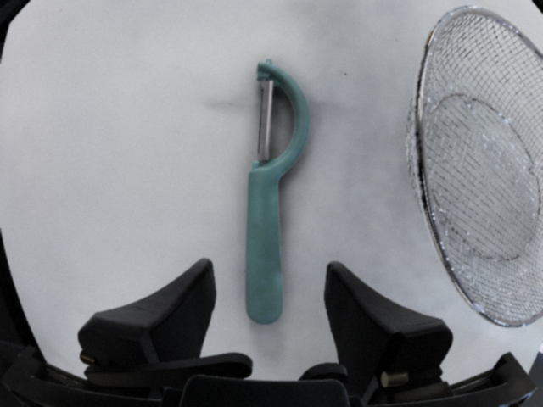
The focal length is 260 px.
Input: Find the real distance, not the image one, between the spot at (69, 239) and the silver wire mesh basket at (421, 150).
Output: 22.5 centimeters.
Input: What's the z-distance of the silver wire mesh basket at (421, 150) from the camera?
Output: 9.7 centimeters.
Input: Which is closer: the teal peeler at (266, 275), the spot at (366, 215)?
Output: The teal peeler at (266, 275).
Input: Can you tell if the spot at (44, 318) is closer to the camera than the spot at (67, 61)? Yes or no?
Output: No.
Input: Between the teal peeler at (266, 275) and the spot at (126, 226), what's the distance?
Output: 9.8 centimeters.
Input: Report the depth value at the spot at (349, 311).
Output: 8.7 centimeters.
Input: How far is the spot at (126, 226) from me, looking through this camera?
Output: 15.5 centimeters.
